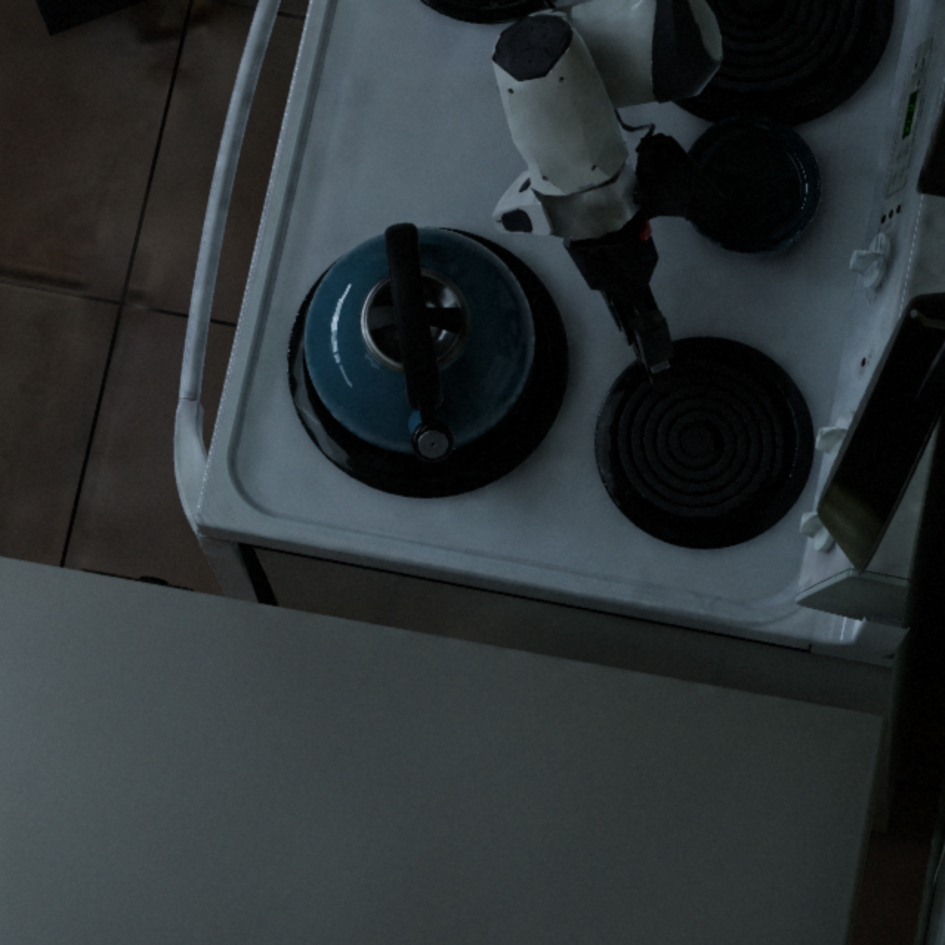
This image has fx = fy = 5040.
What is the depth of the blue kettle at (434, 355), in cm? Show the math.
Actual span ≈ 19.8 cm
Endpoints: (338, 259), (500, 421)
Span in the image = sqrt((500 - 338)^2 + (421 - 259)^2) = 229 px
Distance from the camera = focal length * actual span / span in the image = 5040 * 19.8 / 229 = 435.8 cm
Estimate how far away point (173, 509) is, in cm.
530.5
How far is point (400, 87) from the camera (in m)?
4.50
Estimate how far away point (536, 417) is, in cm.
442.8
